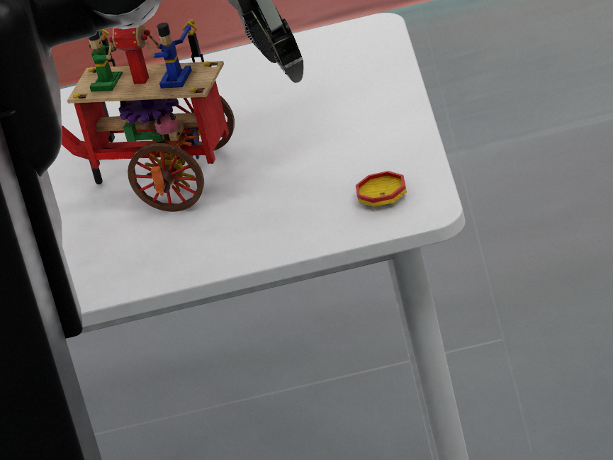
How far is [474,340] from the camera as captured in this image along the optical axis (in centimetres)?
497.4

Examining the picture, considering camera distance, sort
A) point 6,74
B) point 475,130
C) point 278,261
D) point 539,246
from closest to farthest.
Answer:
point 6,74 → point 278,261 → point 539,246 → point 475,130

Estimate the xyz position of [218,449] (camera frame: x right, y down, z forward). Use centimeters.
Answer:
(-13.9, 34.8, 486.1)

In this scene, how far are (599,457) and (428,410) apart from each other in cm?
72.3

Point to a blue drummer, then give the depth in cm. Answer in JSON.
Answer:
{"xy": [166, 37], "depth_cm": 387.6}

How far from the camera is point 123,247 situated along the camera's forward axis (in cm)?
389.3

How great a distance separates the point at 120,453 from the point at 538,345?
0.692 meters

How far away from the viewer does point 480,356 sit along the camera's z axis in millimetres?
4932

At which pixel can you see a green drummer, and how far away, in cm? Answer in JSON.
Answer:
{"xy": [105, 70], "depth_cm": 392.7}

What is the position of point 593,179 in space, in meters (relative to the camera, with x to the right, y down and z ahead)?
(0.499, -0.087, 5.325)

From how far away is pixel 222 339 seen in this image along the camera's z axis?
16.847 ft

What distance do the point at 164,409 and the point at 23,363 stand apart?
5.935 feet

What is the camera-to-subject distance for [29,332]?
3.171 meters

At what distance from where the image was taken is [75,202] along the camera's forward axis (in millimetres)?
4014

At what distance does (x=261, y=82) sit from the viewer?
4.185 m

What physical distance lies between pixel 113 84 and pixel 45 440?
0.798 meters

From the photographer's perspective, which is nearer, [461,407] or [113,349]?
[461,407]

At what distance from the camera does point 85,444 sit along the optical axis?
331.7cm

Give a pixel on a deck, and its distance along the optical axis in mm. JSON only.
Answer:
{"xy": [139, 74], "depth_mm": 3915}

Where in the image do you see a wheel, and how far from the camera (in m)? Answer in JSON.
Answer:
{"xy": [176, 171], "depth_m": 3.906}

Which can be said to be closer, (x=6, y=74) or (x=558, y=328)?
(x=6, y=74)
